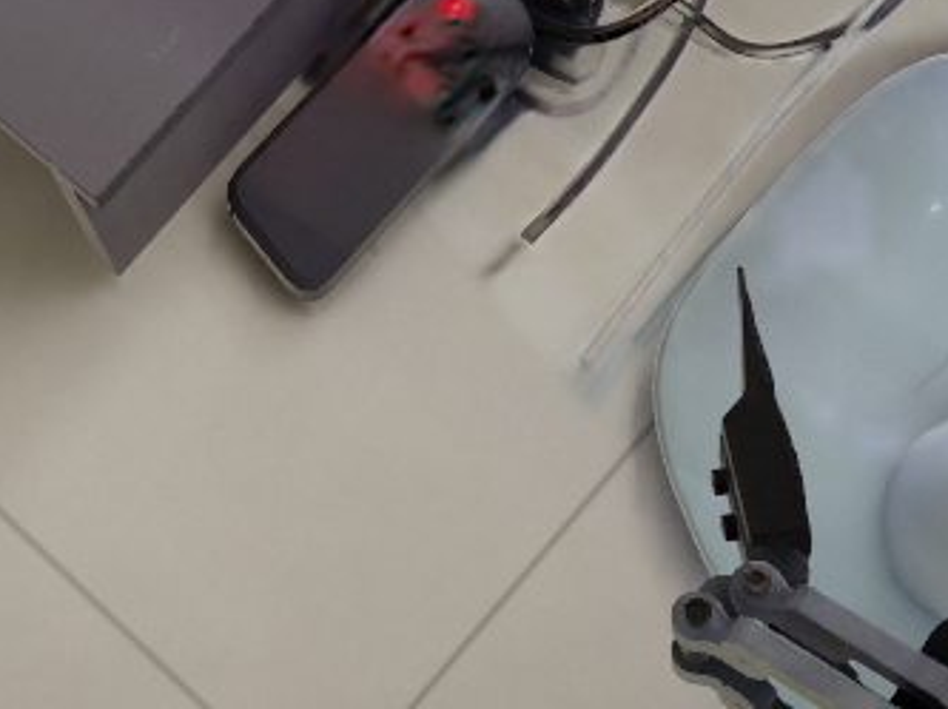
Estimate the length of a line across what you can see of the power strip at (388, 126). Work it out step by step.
Actual size ≈ 7.7 cm
Edge pixels: (329, 71), (437, 173)
Size in pixels = √((437 - 329)² + (173 - 71)²) = 149 px
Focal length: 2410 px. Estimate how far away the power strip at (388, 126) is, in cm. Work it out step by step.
Depth = focal length · actual size / size in pixels = 2410 · 7.7 / 149 = 124.5 cm
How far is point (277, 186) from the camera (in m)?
1.239
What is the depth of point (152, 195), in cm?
121.8
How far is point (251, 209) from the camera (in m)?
1.237
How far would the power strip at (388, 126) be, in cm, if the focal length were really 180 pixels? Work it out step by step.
Depth = focal length · actual size / size in pixels = 180 · 7.7 / 149 = 9.3 cm
